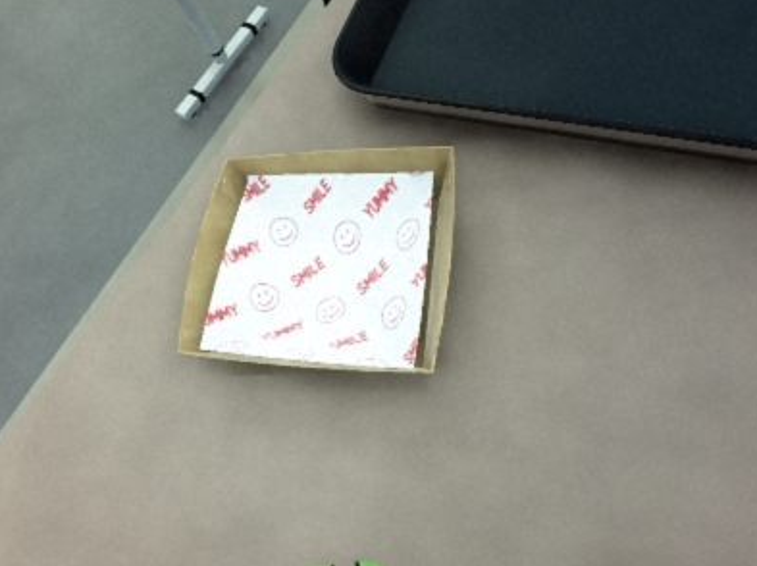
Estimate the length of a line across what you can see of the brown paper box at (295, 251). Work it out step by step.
Real size ≈ 15.1 cm
Opposite edges: (196, 245), (450, 261)
Size in pixels = √((450 − 196)² + (261 − 245)²) = 255 px
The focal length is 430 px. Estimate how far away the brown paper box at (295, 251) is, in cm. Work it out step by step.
Distance from the camera = focal length × real size ÷ size in pixels = 430 × 15.1 ÷ 255 = 25.5 cm
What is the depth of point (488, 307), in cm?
24.0
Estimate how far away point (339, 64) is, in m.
0.277
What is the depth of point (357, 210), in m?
0.267
